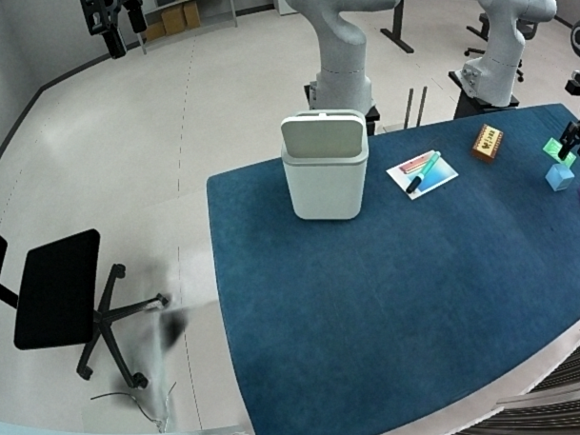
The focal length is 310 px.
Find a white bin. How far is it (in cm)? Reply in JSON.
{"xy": [327, 170], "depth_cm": 47.8}
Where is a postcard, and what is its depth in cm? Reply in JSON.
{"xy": [437, 171], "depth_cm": 66.9}
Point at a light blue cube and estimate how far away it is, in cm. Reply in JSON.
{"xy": [555, 174], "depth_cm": 61.5}
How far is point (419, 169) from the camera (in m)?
0.673
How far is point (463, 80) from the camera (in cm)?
89.8
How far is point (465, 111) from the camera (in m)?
0.934
